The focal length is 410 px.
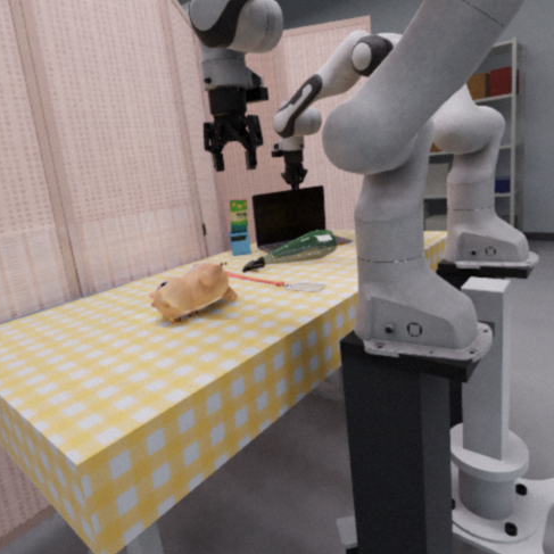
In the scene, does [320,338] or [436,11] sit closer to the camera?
[436,11]

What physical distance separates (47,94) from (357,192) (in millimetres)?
1603

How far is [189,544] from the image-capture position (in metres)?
1.229

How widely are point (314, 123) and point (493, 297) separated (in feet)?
2.891

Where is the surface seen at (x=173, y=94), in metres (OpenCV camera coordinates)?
(-0.383, -0.677, 1.480)

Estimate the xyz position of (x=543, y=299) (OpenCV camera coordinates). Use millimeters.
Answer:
(1694, 141, 2582)

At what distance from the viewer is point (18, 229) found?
117.1 cm

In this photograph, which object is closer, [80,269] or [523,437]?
[80,269]

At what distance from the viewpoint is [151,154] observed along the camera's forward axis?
1.446m

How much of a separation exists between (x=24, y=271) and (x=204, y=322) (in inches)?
25.65

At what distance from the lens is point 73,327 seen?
0.983 meters

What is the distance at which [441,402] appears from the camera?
2.411ft

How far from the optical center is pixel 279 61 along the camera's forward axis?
2.159 metres

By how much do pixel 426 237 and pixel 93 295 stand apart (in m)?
1.127

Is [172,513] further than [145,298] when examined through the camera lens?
Yes

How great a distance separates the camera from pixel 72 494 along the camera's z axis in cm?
55.9

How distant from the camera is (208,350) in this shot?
769 millimetres
